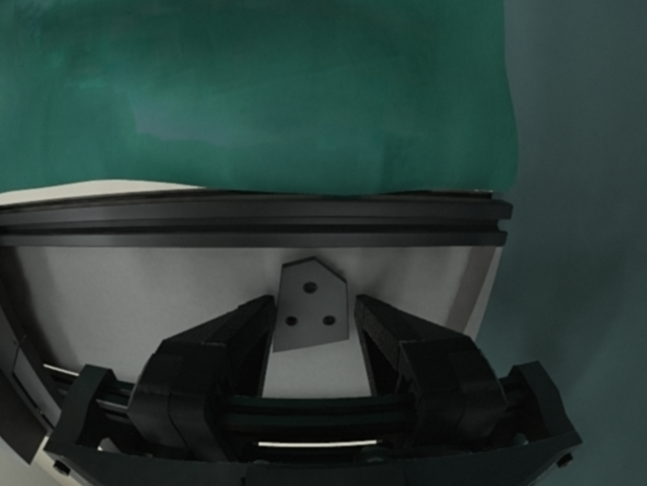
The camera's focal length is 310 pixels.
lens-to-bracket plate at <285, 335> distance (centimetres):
15.9
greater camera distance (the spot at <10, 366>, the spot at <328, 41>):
spot at <10, 366>
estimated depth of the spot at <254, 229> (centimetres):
12.1
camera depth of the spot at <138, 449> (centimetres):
8.0
